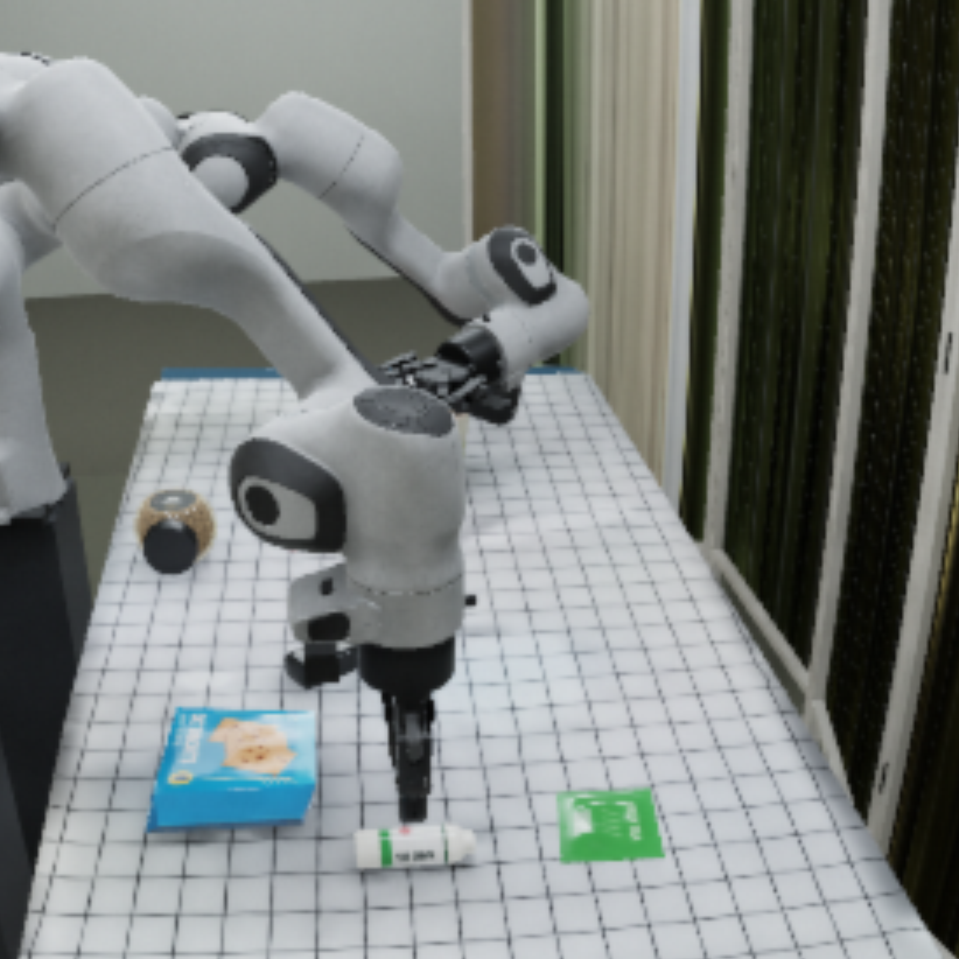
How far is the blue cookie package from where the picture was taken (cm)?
About 114 centimetres
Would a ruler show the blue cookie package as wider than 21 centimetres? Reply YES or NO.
NO
